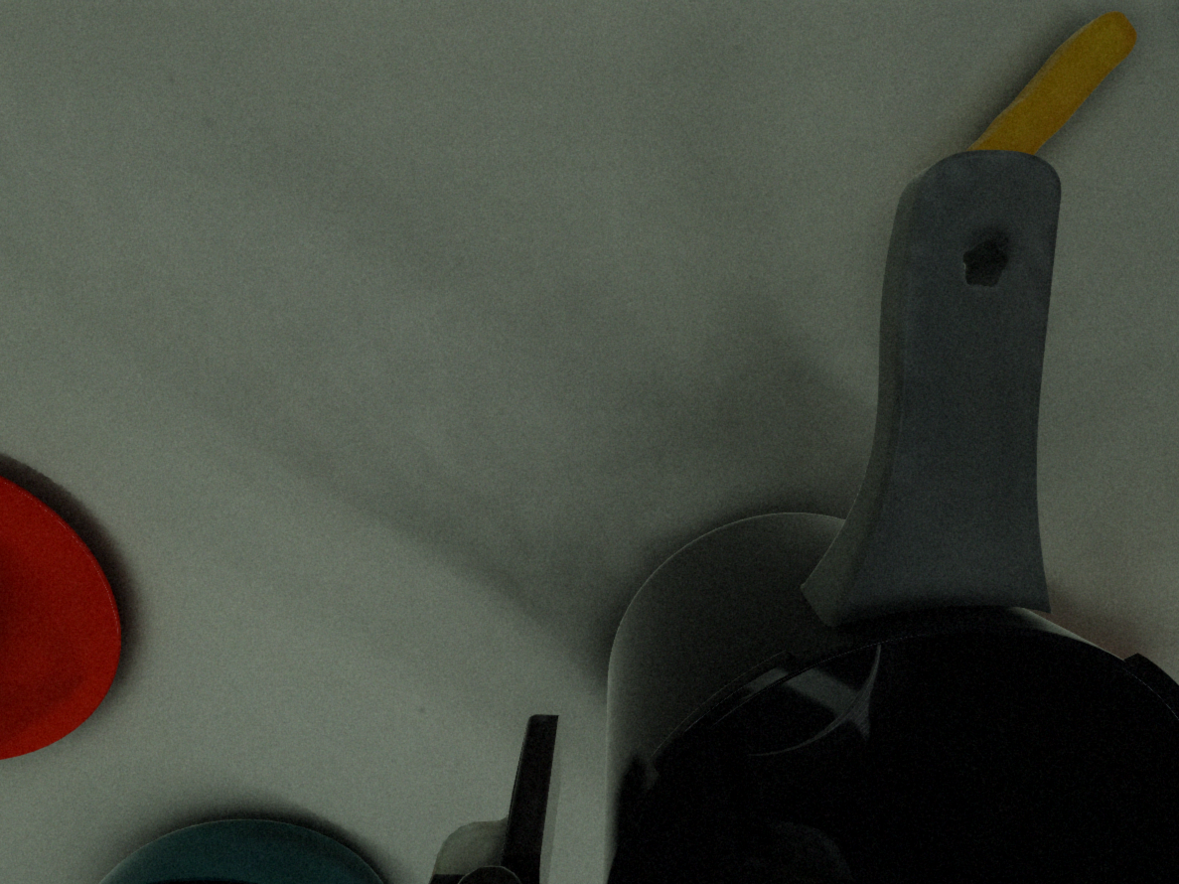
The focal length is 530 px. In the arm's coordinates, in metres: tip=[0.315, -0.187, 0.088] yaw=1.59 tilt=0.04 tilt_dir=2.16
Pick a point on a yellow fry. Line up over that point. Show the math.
Yellow fry: at (1042, 114)
Spot straight below the gripper: (619, 652)
Offset right in the picture: about 0.101 m
Offset up in the picture: about 0.148 m
Picture right, in the arm's axes = (cos(yaw), sin(yaw)) = (cos(1.59), sin(1.59)) = (-0.019, 1.000)
Picture up, in the arm's axes = (-sin(yaw), cos(yaw)) = (-1.000, -0.019)
Move = offset right * picture right + offset up * picture up = 0.101 * (-0.019, 1.000) + 0.148 * (-1.000, -0.019) = (-0.150, 0.098) m
New position = tip + move = (0.315, -0.187) + (-0.150, 0.098) = (0.165, -0.089) m
Distance to move = sqrt((-0.150)^2 + 0.098^2) = 0.179 m
Lined up already (within 0.02 m)? 0.179 >= 0.02, so no
